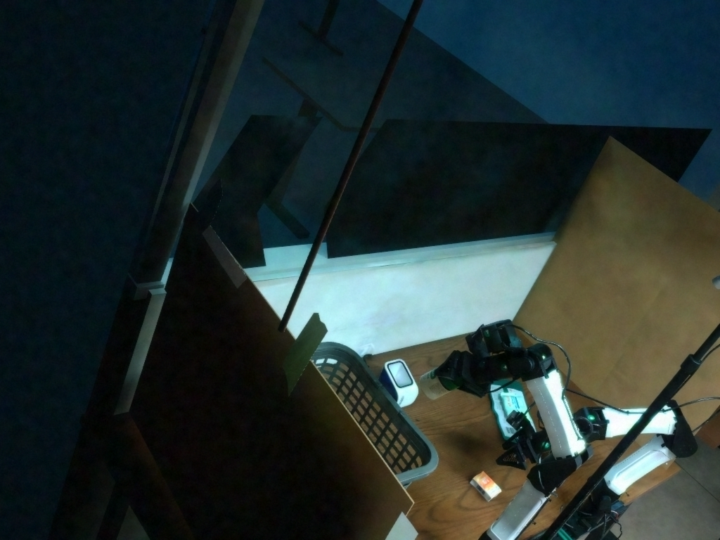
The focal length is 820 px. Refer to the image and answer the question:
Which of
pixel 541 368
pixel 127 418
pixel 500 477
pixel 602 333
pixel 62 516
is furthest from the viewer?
pixel 602 333

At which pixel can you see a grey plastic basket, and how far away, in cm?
[431, 465], 185.5 cm

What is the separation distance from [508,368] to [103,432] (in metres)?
0.952

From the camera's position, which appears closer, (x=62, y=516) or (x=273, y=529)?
(x=273, y=529)

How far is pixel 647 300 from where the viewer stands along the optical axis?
2715mm

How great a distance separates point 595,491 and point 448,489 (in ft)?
1.312

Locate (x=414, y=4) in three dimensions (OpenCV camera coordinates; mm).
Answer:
(78, -378, 1172)

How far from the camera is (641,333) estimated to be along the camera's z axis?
8.997 ft

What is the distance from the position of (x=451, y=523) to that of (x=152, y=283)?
990mm

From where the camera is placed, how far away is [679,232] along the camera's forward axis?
2609 millimetres

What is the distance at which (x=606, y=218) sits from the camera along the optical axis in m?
2.795

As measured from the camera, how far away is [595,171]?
2807 mm

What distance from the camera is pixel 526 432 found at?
7.090 ft

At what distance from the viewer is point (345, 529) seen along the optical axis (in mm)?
1372

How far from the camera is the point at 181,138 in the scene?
64.59 inches

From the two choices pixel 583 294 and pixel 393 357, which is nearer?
pixel 393 357

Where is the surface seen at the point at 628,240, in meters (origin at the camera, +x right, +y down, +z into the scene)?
(0.894, -0.100, 2.743)

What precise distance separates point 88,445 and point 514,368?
3.560 ft

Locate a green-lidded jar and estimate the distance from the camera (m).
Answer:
(432, 389), 1.941 m
